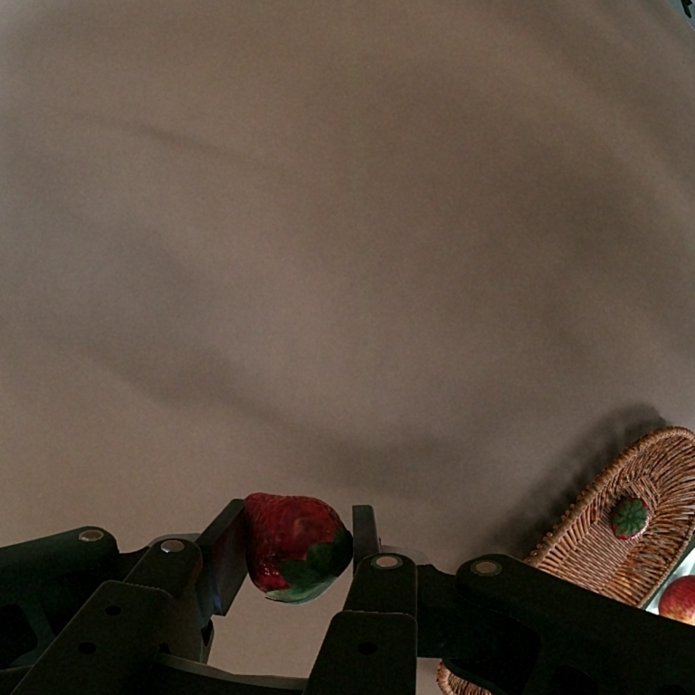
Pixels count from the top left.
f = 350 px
quick one: wrist camera frame, up or down for the fingers to point at the red strawberry at (627, 518)
=> Down.
Is the gripper to the left of the red strawberry at (627, 518) in the image? Answer yes or no.
=> Yes.
Distance the end effector must still advance to draw even with the red strawberry at (627, 518)? (Unit: cm) A rough figure will do.
=> 7 cm.
